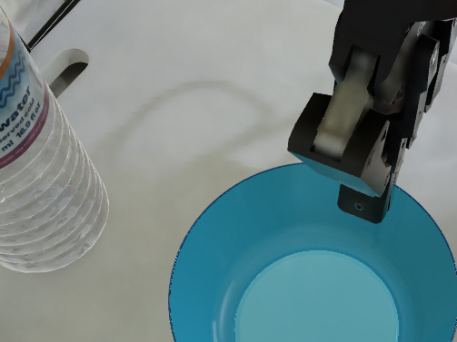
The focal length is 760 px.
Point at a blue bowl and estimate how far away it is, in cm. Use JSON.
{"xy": [354, 306], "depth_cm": 35.4}
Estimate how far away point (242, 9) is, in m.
0.445
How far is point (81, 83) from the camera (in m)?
0.421
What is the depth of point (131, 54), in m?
0.430
